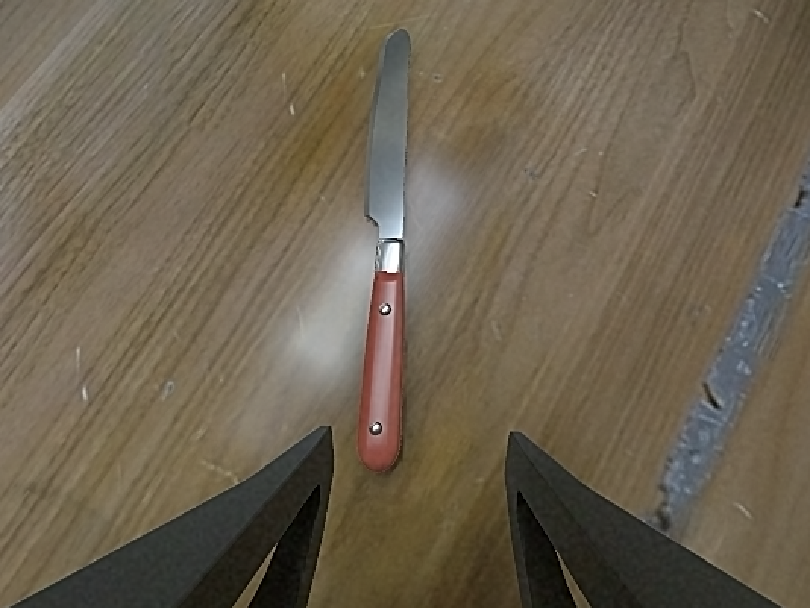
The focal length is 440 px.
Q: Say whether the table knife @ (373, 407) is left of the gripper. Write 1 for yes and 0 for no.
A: 1
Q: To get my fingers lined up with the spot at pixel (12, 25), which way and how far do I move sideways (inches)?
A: 8.0in to the left, more or less.
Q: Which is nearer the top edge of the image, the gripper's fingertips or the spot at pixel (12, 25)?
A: The spot at pixel (12, 25) is closer to the top edge than the gripper's fingertips.
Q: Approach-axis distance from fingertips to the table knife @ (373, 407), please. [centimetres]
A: About 6.1cm.
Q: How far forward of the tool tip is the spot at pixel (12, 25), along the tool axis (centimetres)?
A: About 16.8cm.
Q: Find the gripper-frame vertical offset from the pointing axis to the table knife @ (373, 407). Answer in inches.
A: It's 1.2in down in the gripper's frame.
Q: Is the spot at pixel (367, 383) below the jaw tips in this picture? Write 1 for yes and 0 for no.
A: 0.
